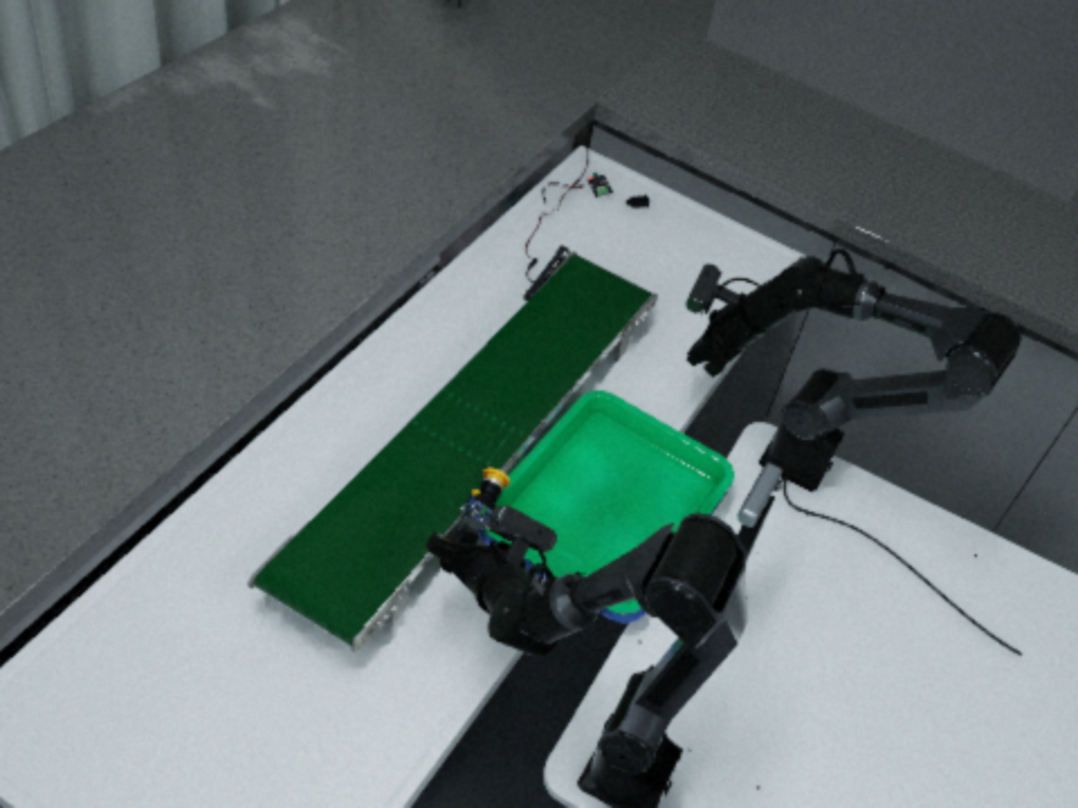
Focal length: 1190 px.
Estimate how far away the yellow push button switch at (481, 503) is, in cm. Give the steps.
Actual size ≈ 8.1 cm
Edges: (469, 525), (500, 471)
Size in the image = √((500 − 469)² + (525 − 471)²) = 62 px
Depth = focal length × actual size / size in the image = 1190 × 8.1 / 62 = 155.5 cm
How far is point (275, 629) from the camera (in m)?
1.437
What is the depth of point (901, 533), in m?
1.728
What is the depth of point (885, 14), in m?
2.547
